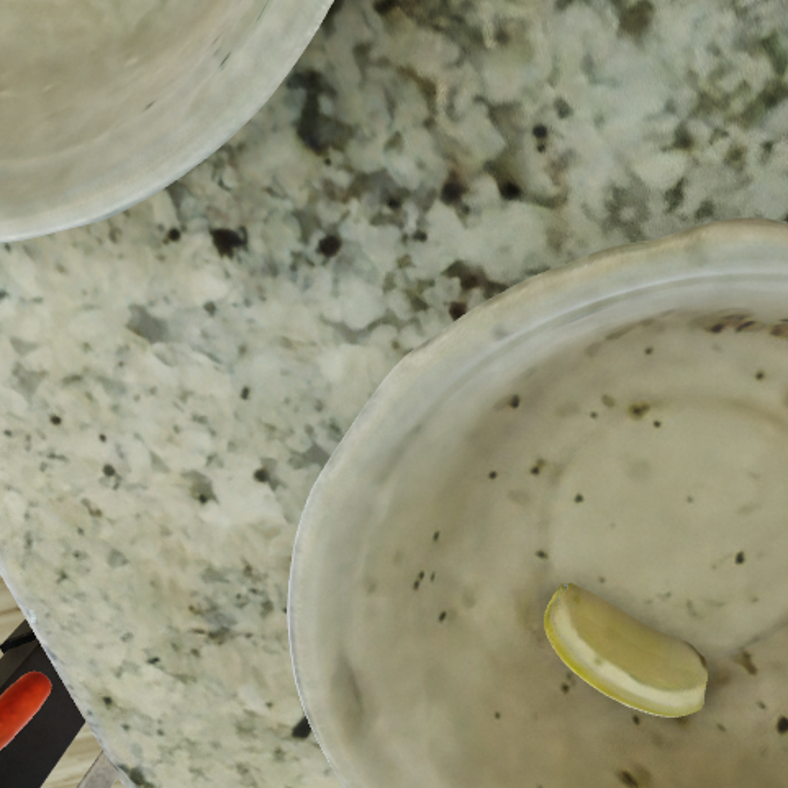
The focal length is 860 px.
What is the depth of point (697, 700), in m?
0.26
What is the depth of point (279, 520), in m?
0.27
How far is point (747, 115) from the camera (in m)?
0.22
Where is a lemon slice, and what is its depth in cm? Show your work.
Location: (595, 636)
Edge pixels: (544, 615), (704, 698)
Apparent size = sqrt((704 - 544)^2 + (698 - 615)^2) = 180 px
Physical size: about 5.4 cm
Depth = focal length * physical size / apparent size = 860 * 5.4 / 180 = 25.8 cm
